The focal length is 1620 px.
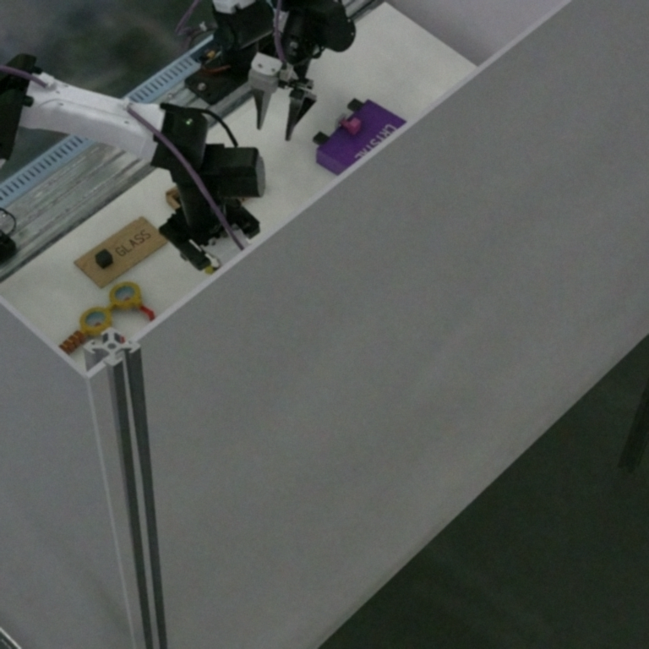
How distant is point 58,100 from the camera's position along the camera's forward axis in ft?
6.857

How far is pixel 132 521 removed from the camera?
1.479m

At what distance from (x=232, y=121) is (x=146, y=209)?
0.228 m

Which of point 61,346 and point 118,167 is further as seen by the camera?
point 118,167

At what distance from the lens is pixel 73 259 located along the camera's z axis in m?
2.478

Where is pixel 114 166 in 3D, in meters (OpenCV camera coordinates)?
(-0.336, -0.252, 2.582)

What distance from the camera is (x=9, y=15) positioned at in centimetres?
276.0

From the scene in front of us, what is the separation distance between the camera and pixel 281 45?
2.449 m

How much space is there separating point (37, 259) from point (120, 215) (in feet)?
0.489

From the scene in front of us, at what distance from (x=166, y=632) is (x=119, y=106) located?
73.1 centimetres

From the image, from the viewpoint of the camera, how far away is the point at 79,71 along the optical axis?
8.830ft

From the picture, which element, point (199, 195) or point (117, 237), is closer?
point (199, 195)

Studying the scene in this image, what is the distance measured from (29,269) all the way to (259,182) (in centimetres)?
47.3

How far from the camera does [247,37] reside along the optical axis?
2.585m

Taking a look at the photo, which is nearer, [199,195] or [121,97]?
[199,195]

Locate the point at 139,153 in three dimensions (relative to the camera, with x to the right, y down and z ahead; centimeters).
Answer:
(-24.4, -22.6, 213.0)

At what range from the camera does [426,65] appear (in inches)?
107.27

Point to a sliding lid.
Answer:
[112, 252]

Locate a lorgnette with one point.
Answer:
(83, 332)
